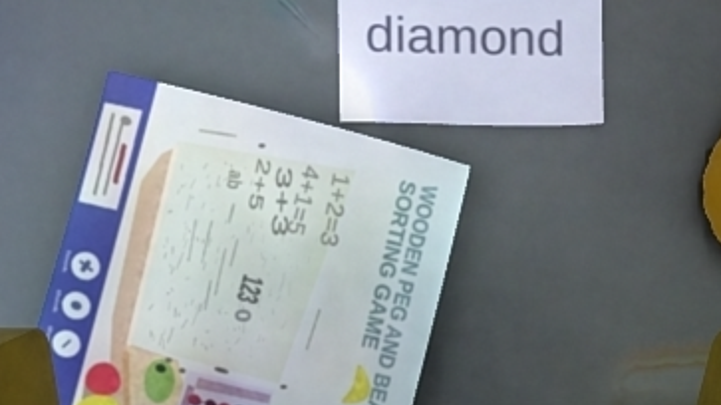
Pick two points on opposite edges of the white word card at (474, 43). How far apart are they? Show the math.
Actual size: about 12.3 cm
Endpoints: (339, 40), (601, 46)
Apparent size = sqrt((601 - 339)^2 + (46 - 40)^2) = 262 px
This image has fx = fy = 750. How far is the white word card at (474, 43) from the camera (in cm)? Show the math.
Distance from the camera = focal length * actual size / apparent size = 750 * 12.3 / 262 = 35.2 cm
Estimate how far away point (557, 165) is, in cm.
35.5
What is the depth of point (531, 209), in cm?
35.5
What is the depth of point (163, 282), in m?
0.322
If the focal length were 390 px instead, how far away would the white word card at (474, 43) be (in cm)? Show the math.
Distance from the camera = focal length * actual size / apparent size = 390 * 12.3 / 262 = 18.3 cm
